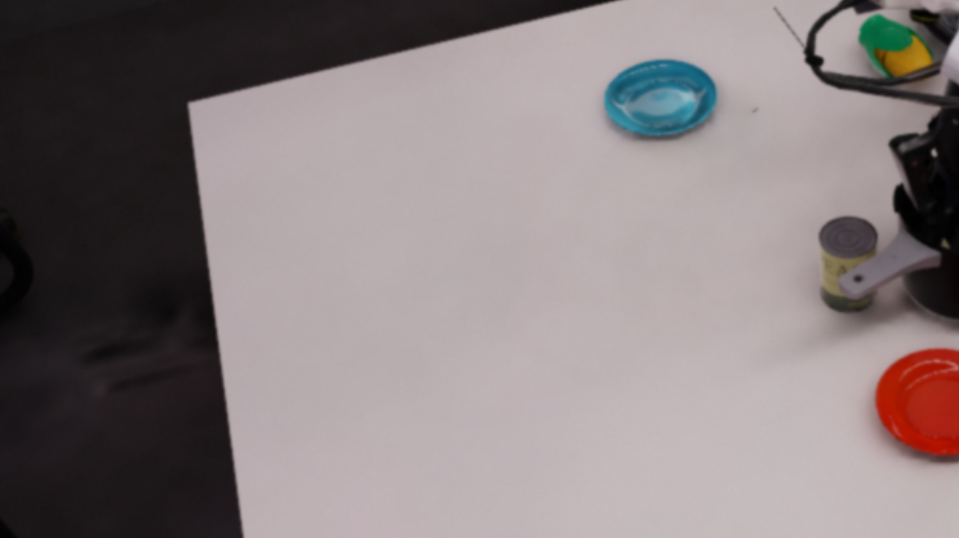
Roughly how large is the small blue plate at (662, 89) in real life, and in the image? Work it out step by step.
Real span ~ 10.0 cm
Edges: (603, 97), (717, 97)
Span in pixels = 717 - 603 = 114 px
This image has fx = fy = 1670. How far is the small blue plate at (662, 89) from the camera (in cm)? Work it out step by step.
Depth = focal length * real span / span in pixels = 1670 * 10.0 / 114 = 146.5 cm
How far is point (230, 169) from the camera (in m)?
1.44
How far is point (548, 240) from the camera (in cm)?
135.6
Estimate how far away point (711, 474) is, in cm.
117.8
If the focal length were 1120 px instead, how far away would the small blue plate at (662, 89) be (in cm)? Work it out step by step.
Depth = focal length * real span / span in pixels = 1120 * 10.0 / 114 = 98.2 cm
